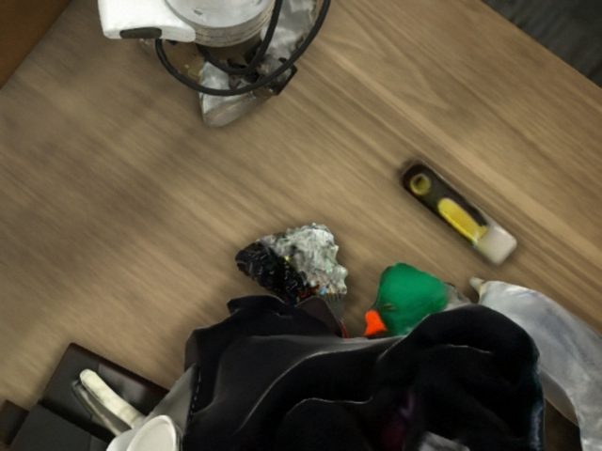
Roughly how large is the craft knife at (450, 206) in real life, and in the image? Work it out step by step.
Actual span ≈ 10.6 cm
Endpoints: (406, 169), (508, 255)
Span in the image = √((508 - 406)² + (255 - 169)²) = 133 px
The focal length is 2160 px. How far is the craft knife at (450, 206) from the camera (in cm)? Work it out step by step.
Depth = focal length × actual span / span in the image = 2160 × 10.6 / 133 = 172.2 cm
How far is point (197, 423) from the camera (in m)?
1.557
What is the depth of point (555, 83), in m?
1.741
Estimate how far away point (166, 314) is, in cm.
169.7
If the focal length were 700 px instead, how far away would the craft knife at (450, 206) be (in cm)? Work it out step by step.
Depth = focal length × actual span / span in the image = 700 × 10.6 / 133 = 55.8 cm
